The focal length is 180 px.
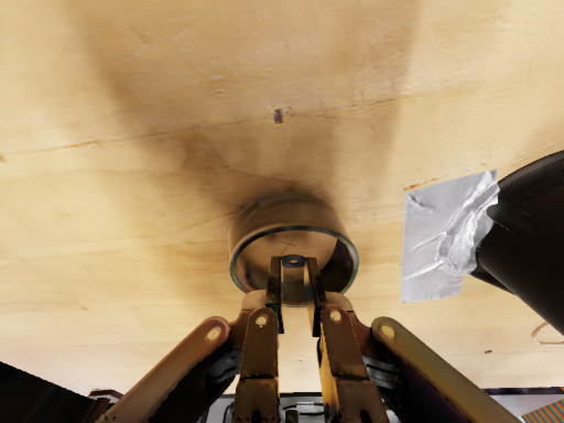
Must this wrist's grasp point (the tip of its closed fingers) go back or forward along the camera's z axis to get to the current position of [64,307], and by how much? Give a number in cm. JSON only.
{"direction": "forward", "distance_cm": 6.7}

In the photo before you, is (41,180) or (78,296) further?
(78,296)

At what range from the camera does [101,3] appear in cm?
6.9

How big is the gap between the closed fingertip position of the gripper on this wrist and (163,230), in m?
0.096

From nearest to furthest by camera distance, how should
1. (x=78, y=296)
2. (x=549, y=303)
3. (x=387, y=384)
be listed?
(x=387, y=384)
(x=549, y=303)
(x=78, y=296)

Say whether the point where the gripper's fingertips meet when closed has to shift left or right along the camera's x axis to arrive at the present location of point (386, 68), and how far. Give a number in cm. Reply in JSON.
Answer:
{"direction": "right", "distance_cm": 3.9}

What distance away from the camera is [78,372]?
289mm

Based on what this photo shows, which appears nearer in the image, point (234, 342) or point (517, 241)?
point (234, 342)

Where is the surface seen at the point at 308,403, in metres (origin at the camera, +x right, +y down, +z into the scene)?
(0.062, 0.444, 0.416)

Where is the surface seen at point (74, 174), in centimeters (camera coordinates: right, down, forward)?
(-12.4, -2.2, 10.7)

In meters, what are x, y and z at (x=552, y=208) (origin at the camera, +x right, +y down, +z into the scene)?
(0.139, -0.001, 0.093)

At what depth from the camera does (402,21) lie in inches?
2.79

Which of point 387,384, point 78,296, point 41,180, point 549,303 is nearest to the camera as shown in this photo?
point 387,384

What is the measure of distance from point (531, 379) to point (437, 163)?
0.447m

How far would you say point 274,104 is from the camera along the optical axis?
0.086 m

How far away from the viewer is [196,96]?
0.085 meters

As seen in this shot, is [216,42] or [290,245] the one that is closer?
[216,42]

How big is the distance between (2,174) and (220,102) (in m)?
0.143

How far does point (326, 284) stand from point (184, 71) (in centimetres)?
15.2

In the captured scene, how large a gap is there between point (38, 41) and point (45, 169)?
0.217ft

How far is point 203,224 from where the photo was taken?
4.94 inches

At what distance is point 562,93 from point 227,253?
201 millimetres

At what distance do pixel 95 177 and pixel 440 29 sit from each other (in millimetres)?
187

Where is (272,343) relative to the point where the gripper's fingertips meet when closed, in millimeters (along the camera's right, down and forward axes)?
(-10, 9, -55)

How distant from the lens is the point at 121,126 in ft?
0.304

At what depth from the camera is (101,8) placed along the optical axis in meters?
0.070

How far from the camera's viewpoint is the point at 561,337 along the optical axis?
8.07 inches
